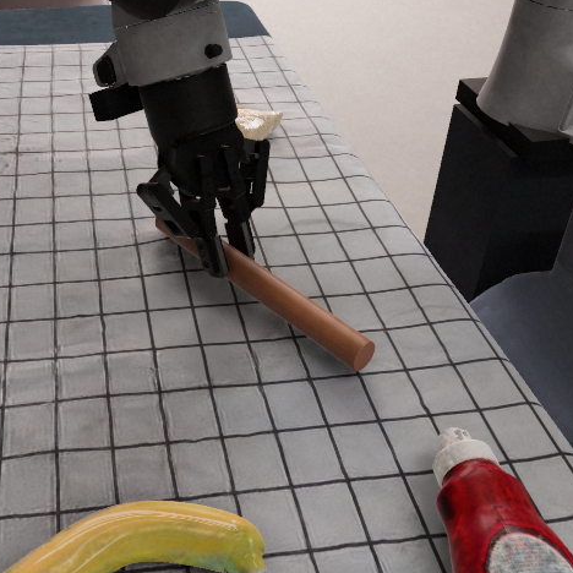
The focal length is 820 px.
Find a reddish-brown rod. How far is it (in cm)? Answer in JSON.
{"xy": [292, 311], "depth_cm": 64.7}
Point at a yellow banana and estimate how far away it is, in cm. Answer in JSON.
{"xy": [107, 530], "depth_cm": 47.6}
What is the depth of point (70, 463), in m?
0.548
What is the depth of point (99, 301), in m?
0.692
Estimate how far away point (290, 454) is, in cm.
56.0
